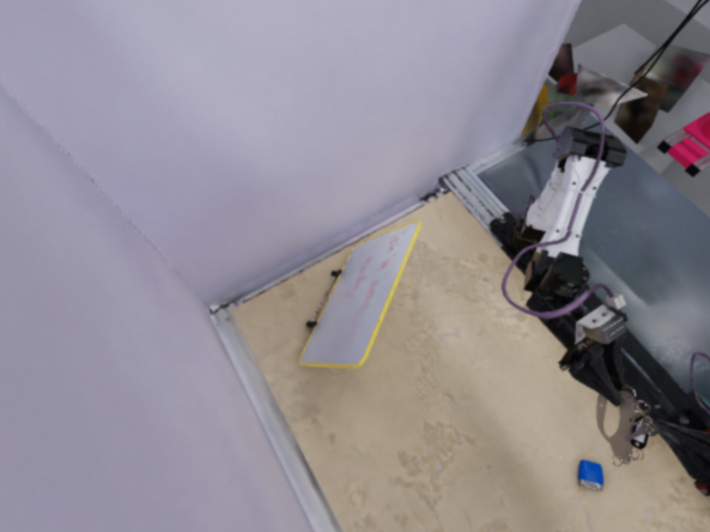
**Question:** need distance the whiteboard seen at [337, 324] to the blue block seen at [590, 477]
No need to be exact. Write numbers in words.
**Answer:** sixty-two centimetres

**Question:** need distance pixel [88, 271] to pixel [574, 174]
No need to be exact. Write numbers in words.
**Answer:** seventy-four centimetres

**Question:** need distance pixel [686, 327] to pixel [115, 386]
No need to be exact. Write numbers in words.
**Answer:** one hundred twenty-two centimetres

